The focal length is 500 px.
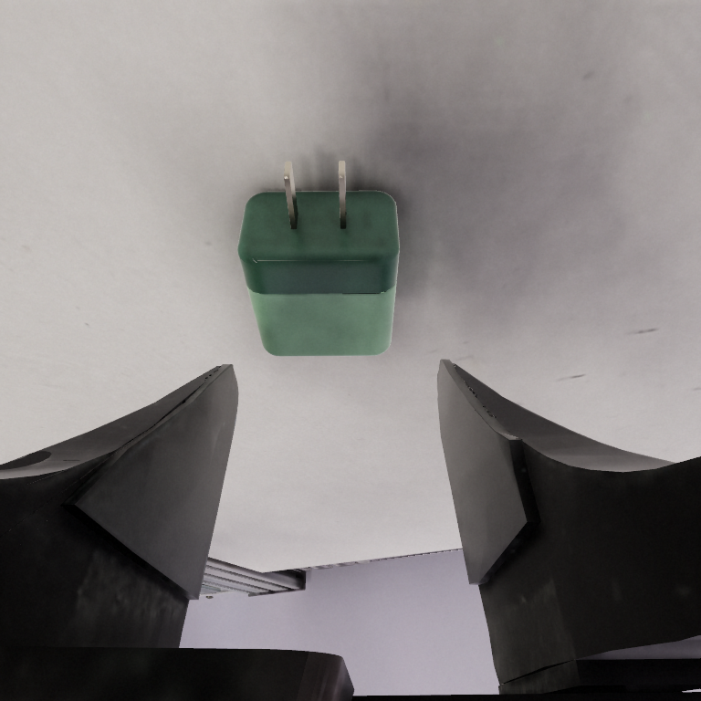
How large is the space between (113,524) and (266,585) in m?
0.600

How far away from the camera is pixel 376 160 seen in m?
0.131

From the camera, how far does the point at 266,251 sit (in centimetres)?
12.4

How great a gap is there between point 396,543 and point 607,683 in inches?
16.16

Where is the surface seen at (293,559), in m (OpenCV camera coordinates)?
(-0.058, 0.210, 0.506)

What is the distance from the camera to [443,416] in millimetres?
139

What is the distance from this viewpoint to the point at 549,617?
0.248 feet

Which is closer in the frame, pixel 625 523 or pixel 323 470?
pixel 625 523

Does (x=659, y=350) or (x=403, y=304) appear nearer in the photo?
(x=403, y=304)

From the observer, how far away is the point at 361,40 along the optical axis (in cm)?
10.7

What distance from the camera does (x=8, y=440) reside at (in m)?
0.274

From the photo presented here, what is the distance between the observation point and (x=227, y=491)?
341 mm

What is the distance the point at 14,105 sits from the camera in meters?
0.119

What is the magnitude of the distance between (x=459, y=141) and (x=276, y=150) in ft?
0.153

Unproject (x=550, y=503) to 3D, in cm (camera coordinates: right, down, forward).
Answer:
(2.9, 2.2, 7.2)

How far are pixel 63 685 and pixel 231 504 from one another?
14.16 inches

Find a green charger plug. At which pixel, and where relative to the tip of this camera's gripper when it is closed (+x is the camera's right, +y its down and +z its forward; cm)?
(344,303), offset (0.3, -1.5, -0.5)

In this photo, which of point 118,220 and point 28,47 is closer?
point 28,47
